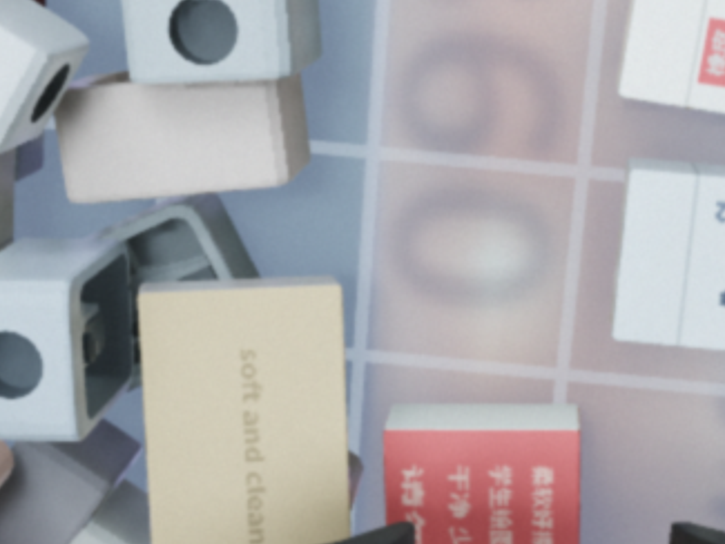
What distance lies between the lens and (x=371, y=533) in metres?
0.195

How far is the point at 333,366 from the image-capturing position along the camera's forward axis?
21.3 centimetres

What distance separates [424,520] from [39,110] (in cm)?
7.5

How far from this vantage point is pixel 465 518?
22.5 centimetres

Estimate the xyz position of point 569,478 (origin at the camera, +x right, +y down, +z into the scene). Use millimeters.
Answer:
(28, 28, 222)

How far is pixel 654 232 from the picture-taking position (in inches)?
8.47

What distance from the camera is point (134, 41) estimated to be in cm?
20.1

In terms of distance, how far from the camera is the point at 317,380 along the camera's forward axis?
21.3cm

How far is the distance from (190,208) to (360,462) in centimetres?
4.6

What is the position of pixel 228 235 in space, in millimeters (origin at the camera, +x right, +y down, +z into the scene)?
(-18, -5, 227)

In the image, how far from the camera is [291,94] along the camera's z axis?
215 millimetres

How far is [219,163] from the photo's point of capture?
20.9 cm

